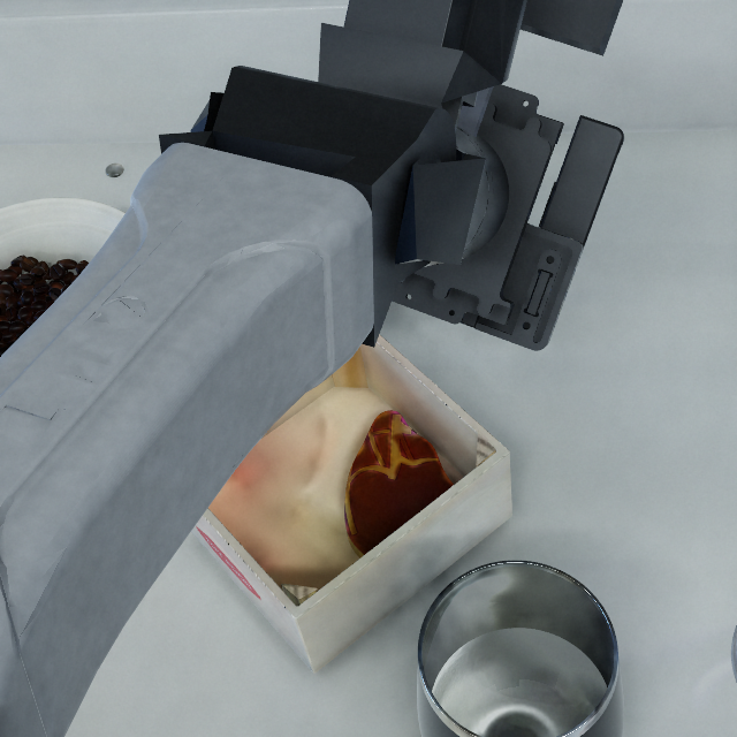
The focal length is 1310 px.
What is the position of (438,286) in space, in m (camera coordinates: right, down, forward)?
(0.029, -0.035, 0.552)

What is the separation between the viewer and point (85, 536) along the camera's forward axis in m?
0.27

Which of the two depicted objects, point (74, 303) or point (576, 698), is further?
point (576, 698)

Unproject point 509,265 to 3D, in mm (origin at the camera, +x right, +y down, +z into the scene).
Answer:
(59, -43, 545)

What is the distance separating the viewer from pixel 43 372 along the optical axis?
0.969 ft

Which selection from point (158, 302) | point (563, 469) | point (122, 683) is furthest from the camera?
point (563, 469)

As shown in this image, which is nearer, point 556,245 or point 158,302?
point 158,302

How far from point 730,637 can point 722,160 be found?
31.8 centimetres

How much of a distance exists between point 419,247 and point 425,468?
31.6 centimetres

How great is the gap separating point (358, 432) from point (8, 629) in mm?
472

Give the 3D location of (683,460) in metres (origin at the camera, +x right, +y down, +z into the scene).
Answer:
(0.165, 0.048, 0.688)

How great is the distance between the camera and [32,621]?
0.26 meters

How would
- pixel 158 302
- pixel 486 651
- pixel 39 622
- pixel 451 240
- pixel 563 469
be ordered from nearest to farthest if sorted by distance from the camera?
pixel 39 622 < pixel 158 302 < pixel 451 240 < pixel 486 651 < pixel 563 469

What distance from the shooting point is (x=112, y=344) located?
0.30 m

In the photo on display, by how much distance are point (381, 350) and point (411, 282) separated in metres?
0.12

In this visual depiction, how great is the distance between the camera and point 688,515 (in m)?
0.67

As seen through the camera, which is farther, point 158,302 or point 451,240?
point 451,240

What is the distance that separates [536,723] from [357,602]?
0.327ft

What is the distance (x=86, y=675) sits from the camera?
0.942 ft

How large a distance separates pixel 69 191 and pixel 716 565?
47.3 cm

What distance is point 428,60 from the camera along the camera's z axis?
0.42 m

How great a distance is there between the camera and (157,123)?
0.86m

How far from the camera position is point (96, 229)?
0.77m
